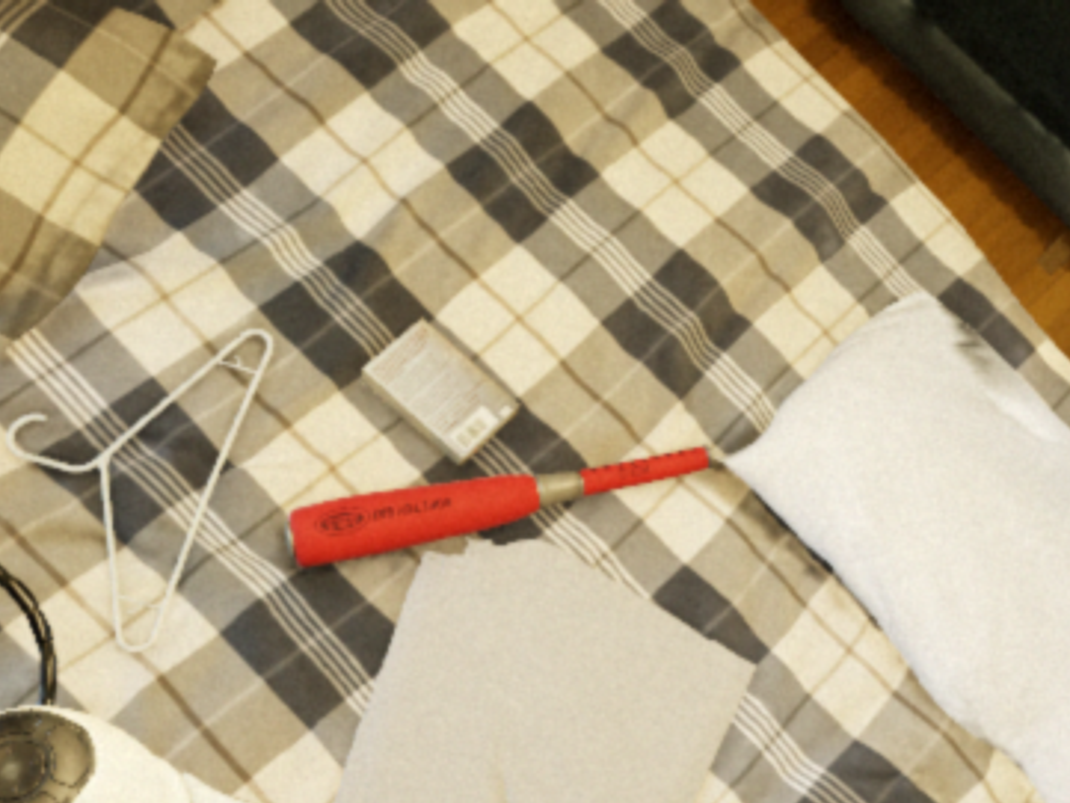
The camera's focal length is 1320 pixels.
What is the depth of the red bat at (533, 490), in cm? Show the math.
Physical size ≈ 53.5 cm
Endpoints: (287, 540), (713, 454)
Size in pixels = √((713 − 287)² + (540 − 454)²) = 435 px
Depth = focal length × physical size / size in pixels = 1320 × 53.5 / 435 = 162.3 cm
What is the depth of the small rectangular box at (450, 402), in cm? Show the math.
Physical size ≈ 17.2 cm
Endpoints: (388, 346), (488, 436)
Size in pixels = √((488 − 388)² + (436 − 346)²) = 135 px
Depth = focal length × physical size / size in pixels = 1320 × 17.2 / 135 = 168.2 cm
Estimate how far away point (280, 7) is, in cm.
179.1
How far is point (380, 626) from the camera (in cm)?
155.7
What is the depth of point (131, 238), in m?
1.66
